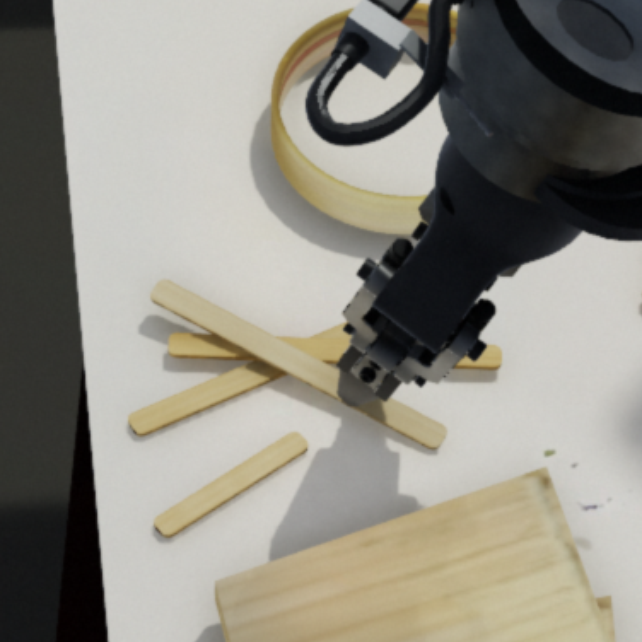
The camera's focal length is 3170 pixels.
Query: What is the Euclidean distance between the yellow tape roll @ x=316, y=185 and the short popsicle stick @ x=241, y=475? [metres]
Result: 0.119 m
Query: The point at x=21, y=458 or the yellow tape roll @ x=316, y=185, which one's closer?
Result: the yellow tape roll @ x=316, y=185
Query: is the tan popsicle stick @ x=320, y=381 nearer to camera compared to the point at x=62, y=429
Write 1 for yes and 0 for no.
Result: 1
